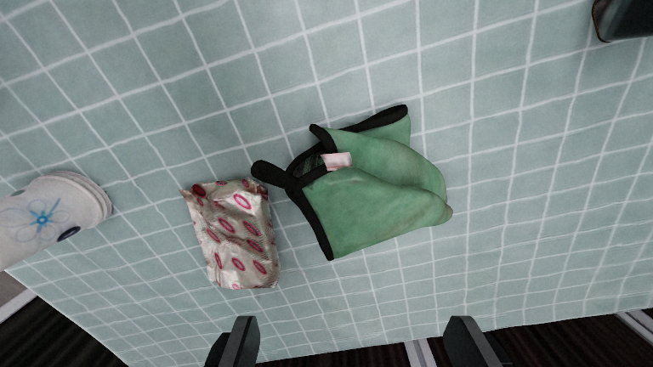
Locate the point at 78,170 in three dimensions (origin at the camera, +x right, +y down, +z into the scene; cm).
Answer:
(-28.5, -1.5, 24.3)

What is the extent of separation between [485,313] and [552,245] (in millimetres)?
158

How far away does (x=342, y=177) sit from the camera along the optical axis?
6.45 inches

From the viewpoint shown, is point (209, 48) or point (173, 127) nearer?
point (209, 48)

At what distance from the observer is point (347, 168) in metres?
0.17

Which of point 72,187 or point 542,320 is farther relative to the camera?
point 542,320

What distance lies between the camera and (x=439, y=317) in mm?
371

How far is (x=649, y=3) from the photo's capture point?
5.79 inches

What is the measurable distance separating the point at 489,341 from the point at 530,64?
0.790 ft

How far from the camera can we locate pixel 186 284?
0.33 m

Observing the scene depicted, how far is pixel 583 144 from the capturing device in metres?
0.23

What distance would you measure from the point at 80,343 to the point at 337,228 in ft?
2.50

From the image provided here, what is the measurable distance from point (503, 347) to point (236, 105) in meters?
0.72

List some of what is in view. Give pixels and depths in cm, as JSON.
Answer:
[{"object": "green cloth", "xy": [377, 189], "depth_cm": 16.7}, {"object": "paper cup", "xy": [103, 203], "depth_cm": 25.2}]

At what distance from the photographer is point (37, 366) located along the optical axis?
450mm

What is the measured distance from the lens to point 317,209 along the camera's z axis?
17.2 cm

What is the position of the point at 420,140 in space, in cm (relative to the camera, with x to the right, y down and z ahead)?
(10.3, -4.7, 23.0)

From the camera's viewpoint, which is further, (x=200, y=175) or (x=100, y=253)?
(x=100, y=253)
